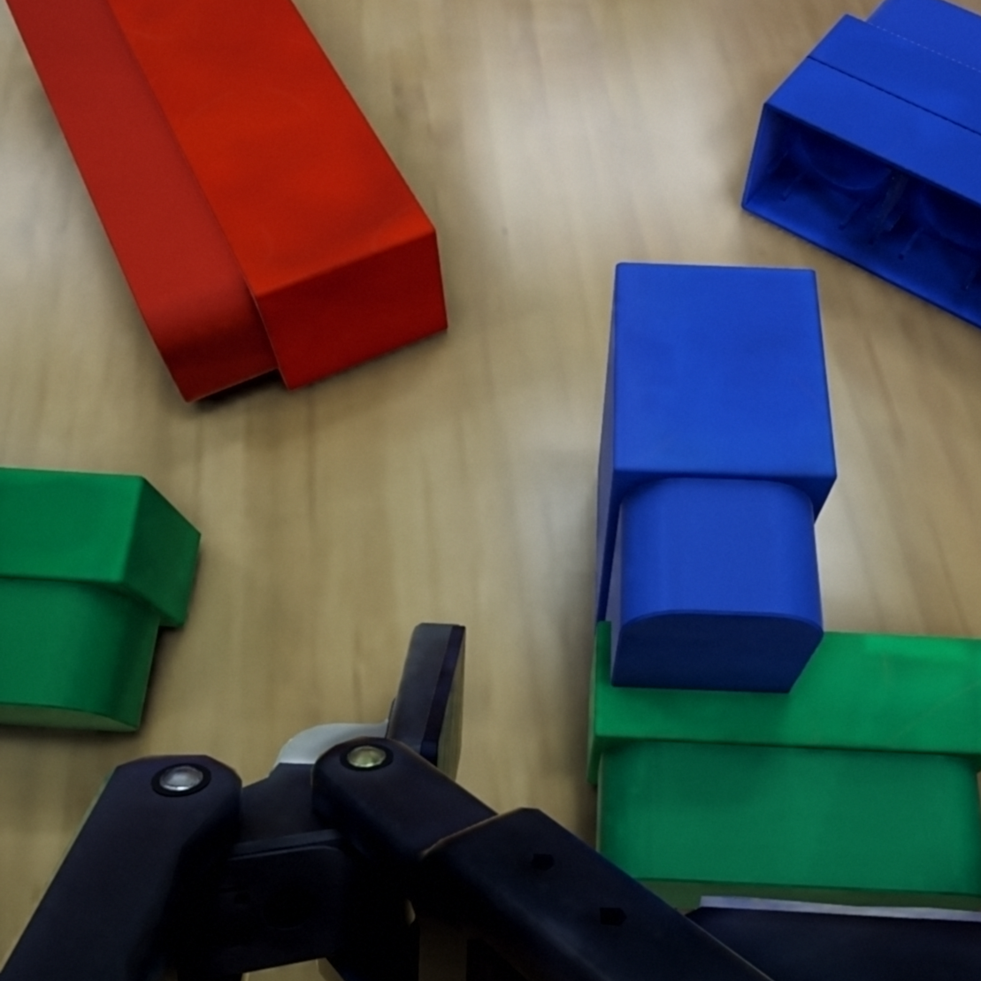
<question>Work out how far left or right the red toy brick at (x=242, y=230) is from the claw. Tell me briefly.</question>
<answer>Should be 9.2 cm to the left.</answer>
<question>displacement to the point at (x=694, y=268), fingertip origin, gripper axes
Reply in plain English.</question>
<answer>To get to the point at (x=694, y=268): 0.8 cm to the left, 6.4 cm up and 0.8 cm forward.</answer>
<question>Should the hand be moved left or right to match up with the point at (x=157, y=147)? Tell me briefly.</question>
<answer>Left, I think.</answer>
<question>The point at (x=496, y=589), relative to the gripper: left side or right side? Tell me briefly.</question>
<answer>Going by the photo, left.</answer>
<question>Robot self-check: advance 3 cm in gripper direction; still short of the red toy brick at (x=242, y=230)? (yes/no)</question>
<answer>yes</answer>
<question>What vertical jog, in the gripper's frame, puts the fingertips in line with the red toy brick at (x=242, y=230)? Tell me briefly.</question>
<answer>A correction of 6.8 cm up.</answer>
